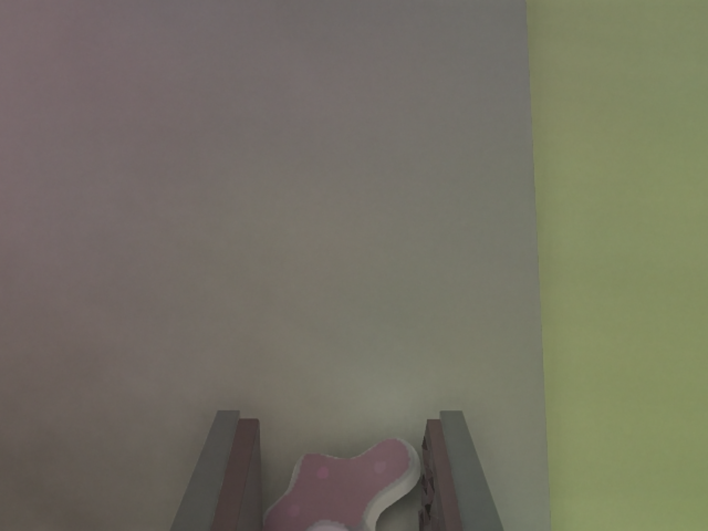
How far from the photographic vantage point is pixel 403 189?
17.2 cm

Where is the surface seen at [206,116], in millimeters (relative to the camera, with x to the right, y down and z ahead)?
(-28, -28, 175)

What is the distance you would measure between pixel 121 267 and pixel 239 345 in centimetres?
2.6

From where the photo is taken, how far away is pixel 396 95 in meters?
0.177

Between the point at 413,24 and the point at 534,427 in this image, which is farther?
the point at 413,24

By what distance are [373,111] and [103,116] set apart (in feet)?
0.169

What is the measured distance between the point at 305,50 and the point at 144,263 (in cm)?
5.2

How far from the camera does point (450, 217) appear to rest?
170 millimetres

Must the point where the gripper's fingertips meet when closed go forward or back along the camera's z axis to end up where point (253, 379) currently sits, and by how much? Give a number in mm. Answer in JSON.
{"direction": "forward", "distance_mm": 21}

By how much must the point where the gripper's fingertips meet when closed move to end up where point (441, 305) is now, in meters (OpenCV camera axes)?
(0.018, -0.024, 0.025)

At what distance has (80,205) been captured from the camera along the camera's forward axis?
170 millimetres

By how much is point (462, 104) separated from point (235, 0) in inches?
1.96

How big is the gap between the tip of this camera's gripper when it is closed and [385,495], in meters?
0.009

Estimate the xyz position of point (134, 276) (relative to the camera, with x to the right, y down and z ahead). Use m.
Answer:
(-0.040, 0.002, 0.166)

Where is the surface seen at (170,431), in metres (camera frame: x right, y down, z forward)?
(-0.032, 0.029, 0.159)

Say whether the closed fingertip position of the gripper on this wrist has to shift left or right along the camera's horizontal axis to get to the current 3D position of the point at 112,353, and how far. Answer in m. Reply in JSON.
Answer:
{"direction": "left", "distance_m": 0.041}

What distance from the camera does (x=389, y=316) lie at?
16.5cm

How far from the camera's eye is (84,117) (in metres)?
0.175

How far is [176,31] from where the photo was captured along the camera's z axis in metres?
0.180

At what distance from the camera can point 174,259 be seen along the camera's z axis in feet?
0.548

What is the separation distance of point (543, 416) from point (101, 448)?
77 millimetres

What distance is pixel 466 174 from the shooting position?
0.173m

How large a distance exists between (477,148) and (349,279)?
0.035 meters
